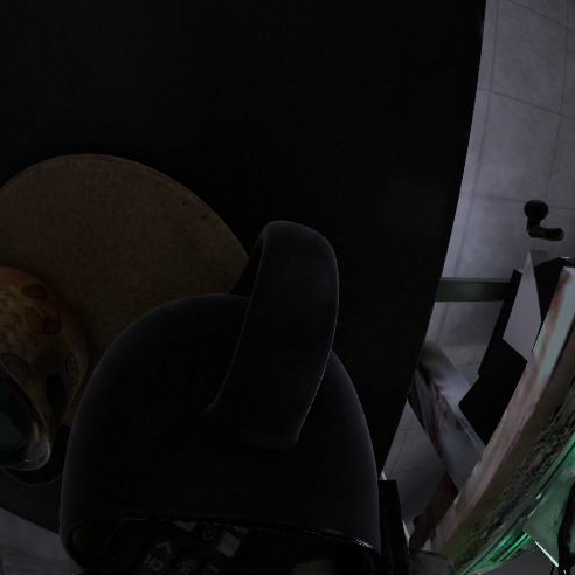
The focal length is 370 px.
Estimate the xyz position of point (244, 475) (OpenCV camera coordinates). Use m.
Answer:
(-0.010, 0.039, 0.070)

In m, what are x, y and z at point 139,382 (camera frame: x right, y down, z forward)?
(-0.037, 0.025, 0.087)

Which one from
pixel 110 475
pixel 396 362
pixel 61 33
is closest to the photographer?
pixel 110 475

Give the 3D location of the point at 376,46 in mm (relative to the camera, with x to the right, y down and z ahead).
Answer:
(39, -110, 141)

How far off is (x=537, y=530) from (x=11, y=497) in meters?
0.578

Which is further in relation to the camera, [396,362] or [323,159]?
[396,362]

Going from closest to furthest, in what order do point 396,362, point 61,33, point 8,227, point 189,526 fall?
point 189,526 → point 61,33 → point 8,227 → point 396,362

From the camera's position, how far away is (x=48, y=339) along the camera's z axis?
0.149 metres

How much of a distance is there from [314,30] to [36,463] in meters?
0.244

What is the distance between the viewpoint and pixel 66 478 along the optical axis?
0.077 metres

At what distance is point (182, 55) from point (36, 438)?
20.7 centimetres

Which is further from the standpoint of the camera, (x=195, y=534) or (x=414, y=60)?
(x=414, y=60)

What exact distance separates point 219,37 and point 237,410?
0.485 ft

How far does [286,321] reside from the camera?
0.226ft

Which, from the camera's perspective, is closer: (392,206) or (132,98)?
(132,98)

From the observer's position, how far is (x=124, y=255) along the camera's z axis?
16.4cm

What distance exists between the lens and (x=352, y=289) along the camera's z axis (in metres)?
0.195

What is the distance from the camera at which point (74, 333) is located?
6.72 inches

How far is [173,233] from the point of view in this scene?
16.2 centimetres

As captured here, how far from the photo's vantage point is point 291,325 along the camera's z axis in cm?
6.9

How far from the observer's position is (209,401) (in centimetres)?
8.2

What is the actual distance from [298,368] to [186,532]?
7.1cm

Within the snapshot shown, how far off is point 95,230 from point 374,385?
184mm
